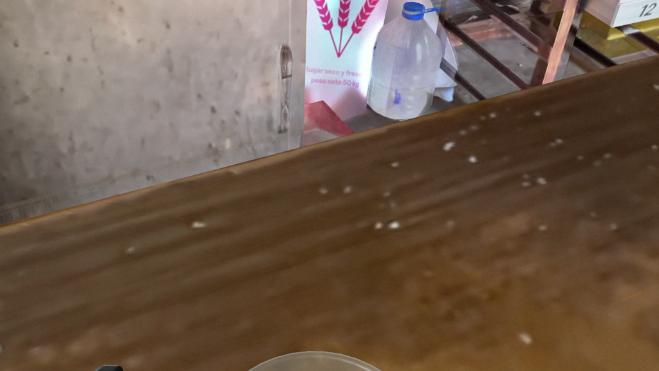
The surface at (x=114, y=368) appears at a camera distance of 105 mm.
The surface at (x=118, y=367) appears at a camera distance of 106 mm.
